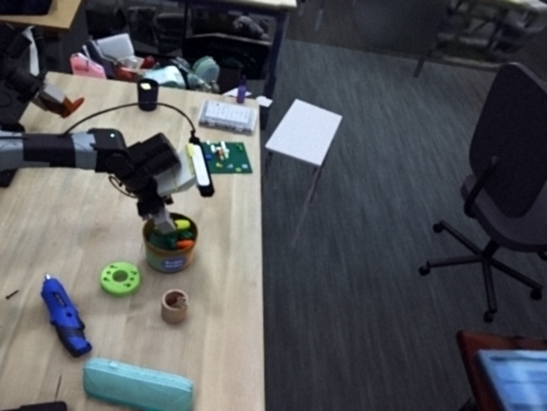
Of the blue electric screwdriver at (72, 340) and the clear plastic parts box at (235, 114), the camera is closer to the blue electric screwdriver.
Of the lime green round disc at (122, 288) and pixel (42, 154), the camera is closer to pixel (42, 154).
Of pixel (68, 10) and the teal pouch at (133, 384), the camera is closer to the teal pouch at (133, 384).
Of pixel (102, 246) and pixel (132, 188), the camera is closer to pixel (132, 188).
The camera is separated from pixel (74, 289) by 1.20m.
In this image, the depth of pixel (28, 58) is roughly 1.32m.
